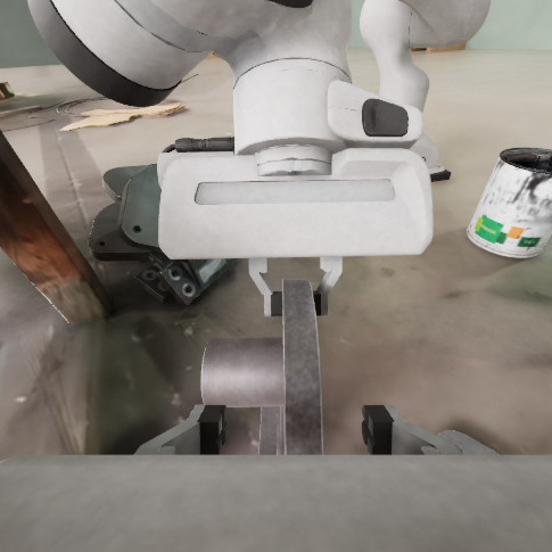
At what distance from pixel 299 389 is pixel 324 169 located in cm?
14.2

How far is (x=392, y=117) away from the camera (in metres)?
0.182

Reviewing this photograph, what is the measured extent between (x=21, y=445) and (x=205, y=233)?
31.8 centimetres

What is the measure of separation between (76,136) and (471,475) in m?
1.680

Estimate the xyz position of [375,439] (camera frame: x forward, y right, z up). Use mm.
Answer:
(125, 43, -71)

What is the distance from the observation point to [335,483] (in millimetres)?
81

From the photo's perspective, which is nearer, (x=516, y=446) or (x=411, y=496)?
(x=411, y=496)

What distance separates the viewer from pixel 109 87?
20.4cm

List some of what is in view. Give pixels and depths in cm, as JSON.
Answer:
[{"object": "jagged tan debris", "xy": [167, 108], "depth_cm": 161.6}, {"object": "grey bracket", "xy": [250, 364], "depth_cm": 19.9}, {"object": "white paint can", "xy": [504, 222], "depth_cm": 48.5}, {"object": "yellow handled paint brush", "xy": [536, 155], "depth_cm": 44.5}]

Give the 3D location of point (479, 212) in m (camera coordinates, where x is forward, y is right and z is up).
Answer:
(0.527, 0.385, 0.120)

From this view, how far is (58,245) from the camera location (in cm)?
35.4

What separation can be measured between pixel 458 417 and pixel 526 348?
0.153 meters

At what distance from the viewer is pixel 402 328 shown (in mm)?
403

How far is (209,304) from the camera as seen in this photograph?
0.457 metres

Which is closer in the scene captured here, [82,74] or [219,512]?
[219,512]

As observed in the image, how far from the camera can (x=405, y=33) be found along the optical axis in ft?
1.921

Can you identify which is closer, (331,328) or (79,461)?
(79,461)

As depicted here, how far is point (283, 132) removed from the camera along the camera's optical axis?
6.88 inches
